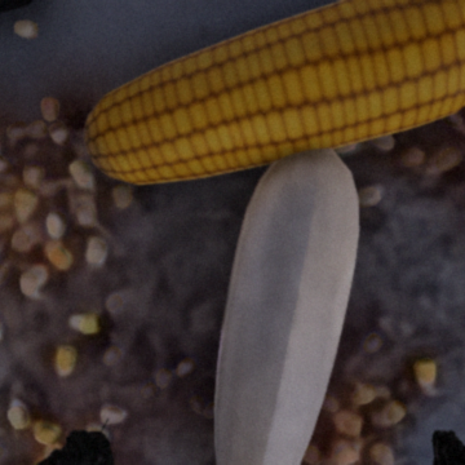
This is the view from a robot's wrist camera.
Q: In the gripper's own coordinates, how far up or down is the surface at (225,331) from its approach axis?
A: down by 12 mm
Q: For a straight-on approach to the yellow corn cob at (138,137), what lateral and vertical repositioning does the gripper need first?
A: left by 45 mm, up by 56 mm
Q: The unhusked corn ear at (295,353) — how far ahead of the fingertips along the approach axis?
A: 57 mm
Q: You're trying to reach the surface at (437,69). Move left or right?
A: right
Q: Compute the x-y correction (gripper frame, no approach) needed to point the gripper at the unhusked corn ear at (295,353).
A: right by 8 mm, down by 12 mm
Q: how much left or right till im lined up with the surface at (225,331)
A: left by 17 mm
